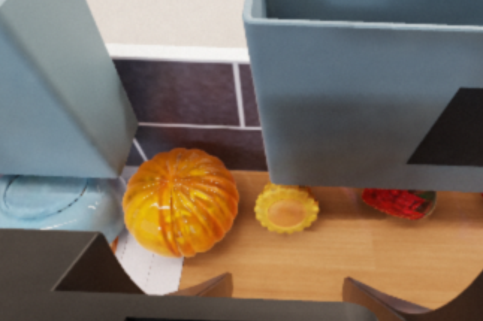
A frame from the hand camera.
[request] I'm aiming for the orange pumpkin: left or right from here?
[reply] left
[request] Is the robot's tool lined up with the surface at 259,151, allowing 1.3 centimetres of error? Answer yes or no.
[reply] no
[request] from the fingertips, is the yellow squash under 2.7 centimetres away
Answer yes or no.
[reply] no
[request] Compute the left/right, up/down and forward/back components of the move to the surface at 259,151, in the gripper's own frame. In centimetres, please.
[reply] 1.9 centimetres left, 2.3 centimetres up, 8.1 centimetres forward
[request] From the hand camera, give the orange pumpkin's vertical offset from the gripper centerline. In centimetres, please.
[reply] 2.3 centimetres up
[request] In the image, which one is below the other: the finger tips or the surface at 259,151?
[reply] the finger tips
